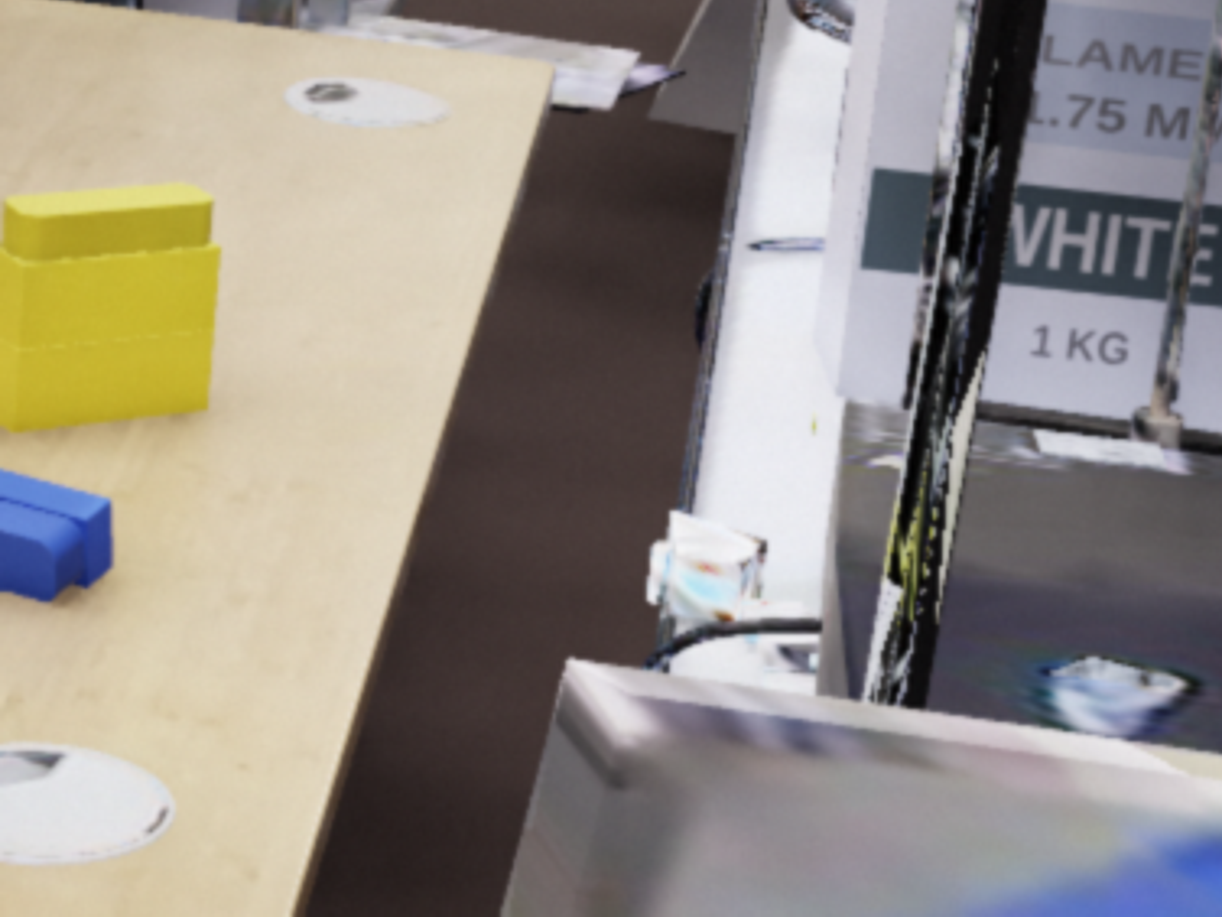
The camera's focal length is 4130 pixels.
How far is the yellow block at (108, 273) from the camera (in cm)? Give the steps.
Actual size ≈ 6.4 cm
Endpoints: (102, 189), (114, 338)
Size in pixels = √((114 − 102)² + (338 − 189)²) = 149 px
Depth = focal length × actual size / size in pixels = 4130 × 6.4 / 149 = 177.4 cm
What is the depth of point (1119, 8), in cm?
176.0
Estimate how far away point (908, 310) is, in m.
1.80
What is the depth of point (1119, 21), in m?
1.76
